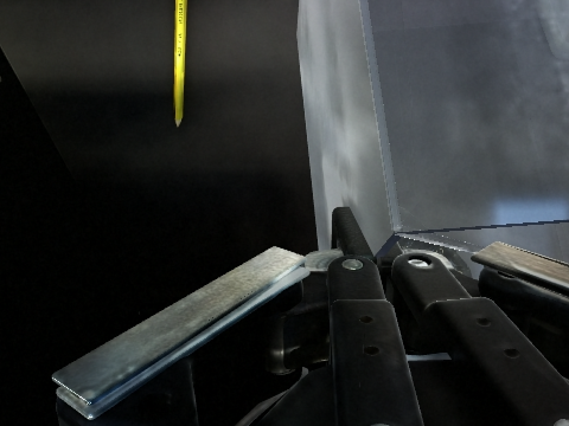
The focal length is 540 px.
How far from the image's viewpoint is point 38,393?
0.431 m

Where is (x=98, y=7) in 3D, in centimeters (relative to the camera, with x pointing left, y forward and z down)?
(12.4, 35.5, -13.8)

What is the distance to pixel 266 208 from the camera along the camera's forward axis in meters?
0.569

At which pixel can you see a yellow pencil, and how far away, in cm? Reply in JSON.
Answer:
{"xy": [179, 79], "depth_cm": 40.2}

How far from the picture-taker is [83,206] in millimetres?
545

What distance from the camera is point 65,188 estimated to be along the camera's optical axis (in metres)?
0.499

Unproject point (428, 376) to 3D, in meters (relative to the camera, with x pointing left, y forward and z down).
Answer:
(-0.024, 0.094, 0.028)

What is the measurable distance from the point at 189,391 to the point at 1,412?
0.359 metres

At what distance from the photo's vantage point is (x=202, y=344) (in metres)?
0.098

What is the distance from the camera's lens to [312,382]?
92 millimetres

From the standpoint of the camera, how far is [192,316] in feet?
0.329

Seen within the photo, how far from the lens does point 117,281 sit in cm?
65.9

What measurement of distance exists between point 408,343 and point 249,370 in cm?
3.8

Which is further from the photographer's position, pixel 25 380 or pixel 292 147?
pixel 292 147

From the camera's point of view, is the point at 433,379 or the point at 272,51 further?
the point at 272,51

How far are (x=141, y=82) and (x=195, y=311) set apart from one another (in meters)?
0.346

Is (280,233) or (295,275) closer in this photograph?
(295,275)

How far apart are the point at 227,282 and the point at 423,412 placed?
45 mm
